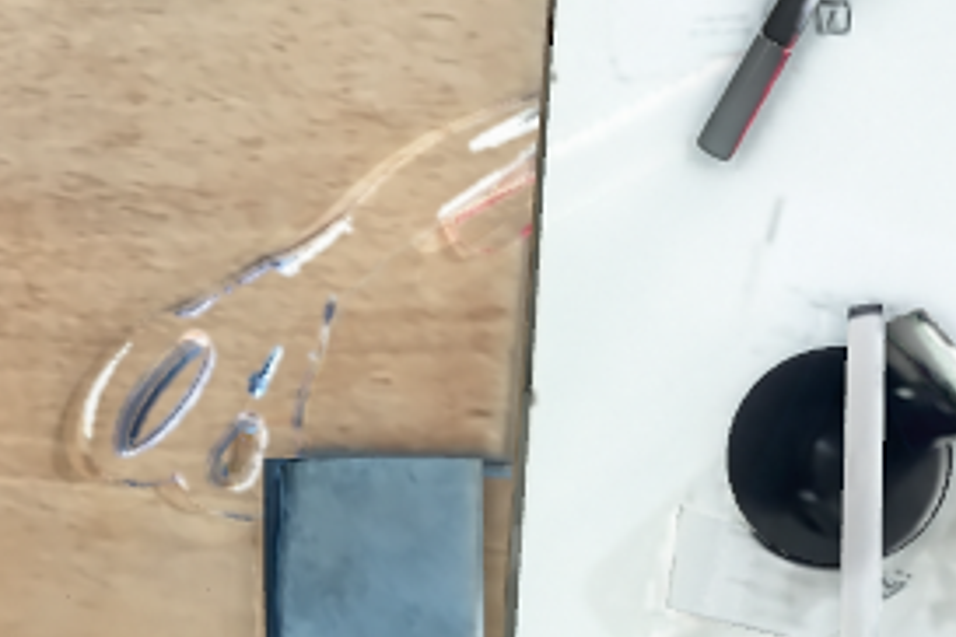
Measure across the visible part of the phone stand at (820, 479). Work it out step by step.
True span ≈ 8.5 cm
Edges: (728, 437), (927, 528)
Span in the image = √((927 - 728)² + (528 - 437)²) = 219 px
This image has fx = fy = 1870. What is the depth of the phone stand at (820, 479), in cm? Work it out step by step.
Depth = focal length · true span / span in the image = 1870 · 8.5 / 219 = 72.6 cm
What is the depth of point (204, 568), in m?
0.749
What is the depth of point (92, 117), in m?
0.730
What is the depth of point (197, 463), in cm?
74.4
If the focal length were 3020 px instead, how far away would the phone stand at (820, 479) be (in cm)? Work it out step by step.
Depth = focal length · true span / span in the image = 3020 · 8.5 / 219 = 117.2 cm
